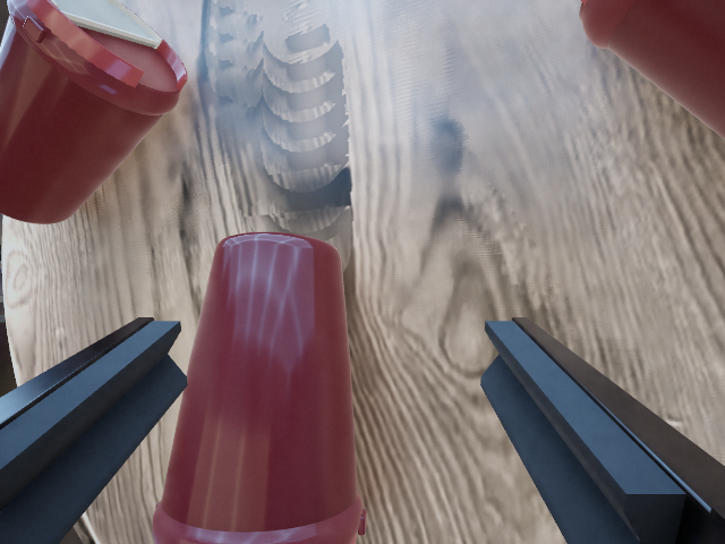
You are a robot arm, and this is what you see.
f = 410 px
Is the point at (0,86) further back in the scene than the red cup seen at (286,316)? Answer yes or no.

Yes

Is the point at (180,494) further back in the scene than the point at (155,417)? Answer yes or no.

Yes

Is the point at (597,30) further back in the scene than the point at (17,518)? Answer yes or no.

Yes

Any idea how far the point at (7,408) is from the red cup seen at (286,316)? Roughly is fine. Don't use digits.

Four inches

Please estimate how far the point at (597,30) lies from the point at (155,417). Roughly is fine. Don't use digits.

Seven inches

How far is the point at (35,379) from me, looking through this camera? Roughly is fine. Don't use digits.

Three inches

